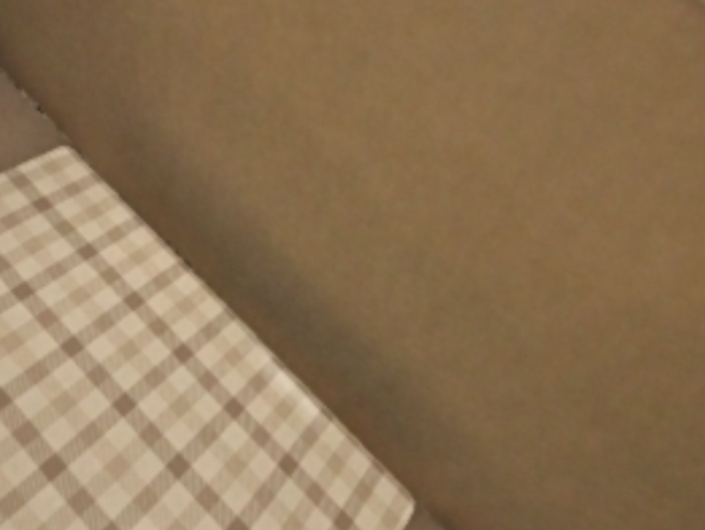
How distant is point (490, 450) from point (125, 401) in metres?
0.069

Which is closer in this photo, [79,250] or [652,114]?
[652,114]

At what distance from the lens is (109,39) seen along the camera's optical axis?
9.1 cm

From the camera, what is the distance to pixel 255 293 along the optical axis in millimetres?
112

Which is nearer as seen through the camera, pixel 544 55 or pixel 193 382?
pixel 544 55

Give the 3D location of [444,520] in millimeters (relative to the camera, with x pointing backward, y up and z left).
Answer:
(-119, -63, -21)

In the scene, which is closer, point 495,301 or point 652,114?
point 652,114

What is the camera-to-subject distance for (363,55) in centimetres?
6.6

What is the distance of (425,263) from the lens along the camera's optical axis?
80 mm

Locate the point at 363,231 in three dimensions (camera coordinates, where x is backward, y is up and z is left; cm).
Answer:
(-8.3, 0.5, -0.1)

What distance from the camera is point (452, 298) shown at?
8.1cm

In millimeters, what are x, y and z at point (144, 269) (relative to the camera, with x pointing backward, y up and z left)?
(-83, -1, 41)

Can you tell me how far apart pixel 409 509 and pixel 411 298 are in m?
0.039

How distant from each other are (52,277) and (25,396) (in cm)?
2.2

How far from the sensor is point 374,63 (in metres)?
0.066

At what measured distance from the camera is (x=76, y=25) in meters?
0.094

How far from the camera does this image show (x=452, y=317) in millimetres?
83

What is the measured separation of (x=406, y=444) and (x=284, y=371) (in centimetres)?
3.9

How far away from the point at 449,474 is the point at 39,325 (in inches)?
3.56

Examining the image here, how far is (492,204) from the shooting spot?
0.225 ft

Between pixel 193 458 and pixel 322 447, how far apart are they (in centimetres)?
2.4
